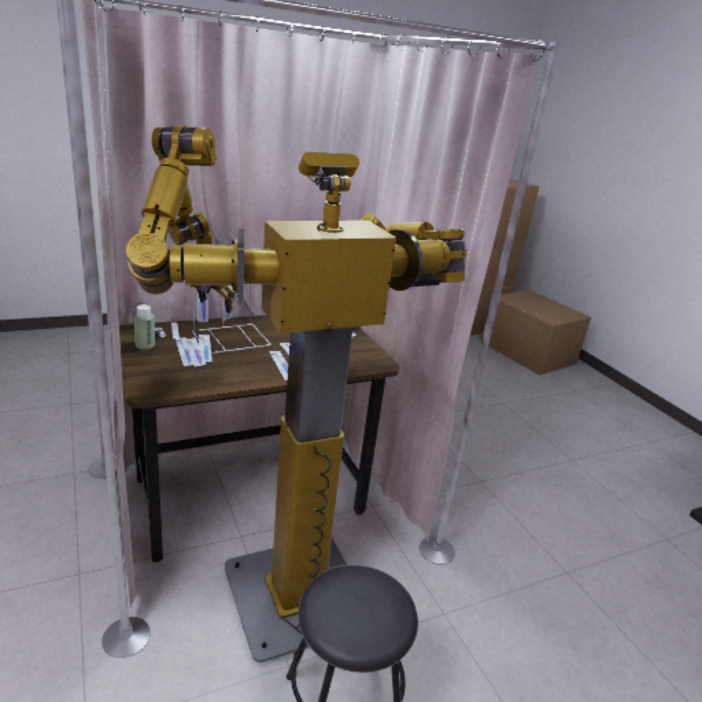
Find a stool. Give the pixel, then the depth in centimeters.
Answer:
(332, 610), 154.2 centimeters

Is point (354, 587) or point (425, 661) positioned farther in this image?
point (425, 661)

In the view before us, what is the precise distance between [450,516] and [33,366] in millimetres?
2497

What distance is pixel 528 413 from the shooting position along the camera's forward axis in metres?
3.505

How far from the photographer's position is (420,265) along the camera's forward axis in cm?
161.8

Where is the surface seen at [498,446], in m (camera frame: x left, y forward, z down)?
(-0.800, 3.154, 0.517)

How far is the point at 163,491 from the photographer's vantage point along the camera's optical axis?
2.555 m

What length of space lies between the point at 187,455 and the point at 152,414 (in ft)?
3.077

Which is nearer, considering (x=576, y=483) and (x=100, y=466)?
(x=100, y=466)

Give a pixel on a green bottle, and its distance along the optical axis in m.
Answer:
(140,331), 2.113 m

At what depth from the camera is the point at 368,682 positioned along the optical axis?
186.7 centimetres

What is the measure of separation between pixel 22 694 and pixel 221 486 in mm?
1068

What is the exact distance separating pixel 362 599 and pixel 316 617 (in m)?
0.140

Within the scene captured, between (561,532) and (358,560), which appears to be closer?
(358,560)

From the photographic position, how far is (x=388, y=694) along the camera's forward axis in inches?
72.34

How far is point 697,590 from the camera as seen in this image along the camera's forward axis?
237.3 cm

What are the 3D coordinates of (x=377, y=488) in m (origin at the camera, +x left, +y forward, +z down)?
(-0.126, 2.727, 0.647)

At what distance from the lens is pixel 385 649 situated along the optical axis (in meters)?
1.460

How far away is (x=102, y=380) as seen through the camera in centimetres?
147.2
